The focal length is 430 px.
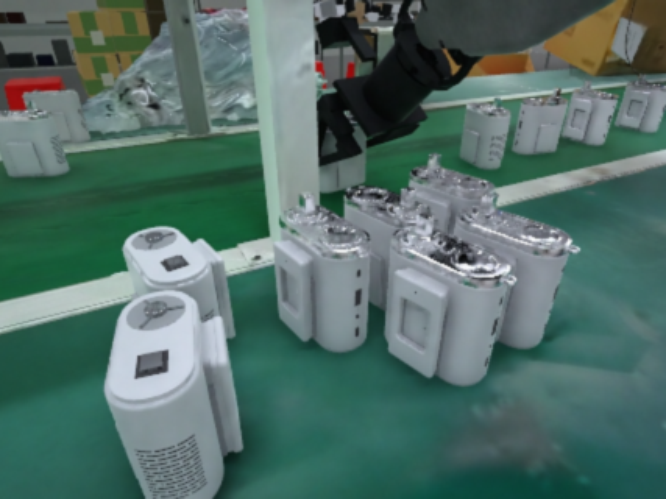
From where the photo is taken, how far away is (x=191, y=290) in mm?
230

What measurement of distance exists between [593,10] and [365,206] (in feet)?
0.551

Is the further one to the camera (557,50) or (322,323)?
(557,50)

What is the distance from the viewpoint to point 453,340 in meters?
0.244

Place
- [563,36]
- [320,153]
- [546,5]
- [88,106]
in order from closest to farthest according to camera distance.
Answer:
[546,5]
[320,153]
[88,106]
[563,36]

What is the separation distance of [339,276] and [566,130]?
655 millimetres

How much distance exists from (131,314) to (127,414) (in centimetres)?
5.4

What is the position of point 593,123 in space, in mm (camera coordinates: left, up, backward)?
(-429, 207, -689)

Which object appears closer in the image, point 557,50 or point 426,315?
point 426,315

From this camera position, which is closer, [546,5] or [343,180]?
[546,5]

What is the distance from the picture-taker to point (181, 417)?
6.64 inches

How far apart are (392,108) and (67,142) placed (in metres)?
0.552

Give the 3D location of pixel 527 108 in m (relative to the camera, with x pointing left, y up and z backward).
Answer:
(-0.291, 0.211, -0.629)

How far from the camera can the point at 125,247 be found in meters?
0.260

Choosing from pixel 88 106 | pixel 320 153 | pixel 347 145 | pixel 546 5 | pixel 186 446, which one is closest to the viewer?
pixel 186 446

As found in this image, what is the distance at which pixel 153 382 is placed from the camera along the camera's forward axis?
0.165m

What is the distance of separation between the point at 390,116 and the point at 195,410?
1.119 feet

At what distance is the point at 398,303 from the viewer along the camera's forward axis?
252 mm

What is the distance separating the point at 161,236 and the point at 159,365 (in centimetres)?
11.2

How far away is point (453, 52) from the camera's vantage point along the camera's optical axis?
351 millimetres

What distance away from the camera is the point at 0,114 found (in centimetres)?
54.2

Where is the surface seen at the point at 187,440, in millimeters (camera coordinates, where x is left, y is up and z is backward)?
(59, -78, -176)

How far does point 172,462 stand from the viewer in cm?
17.7
